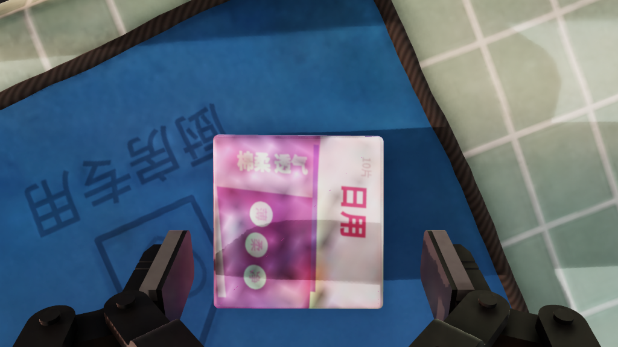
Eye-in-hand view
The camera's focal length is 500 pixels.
- Guess how far the surface at x=404, y=202 is from the lens. In centimeters, please.
- 23.1cm.
- Tell me the distance from the camera to the surface at x=450, y=251. In centimeters, please.
- 16.3cm.
- Which sits in front relative to the camera, the surface at x=350, y=146 or the surface at x=503, y=324?
- The surface at x=503, y=324.
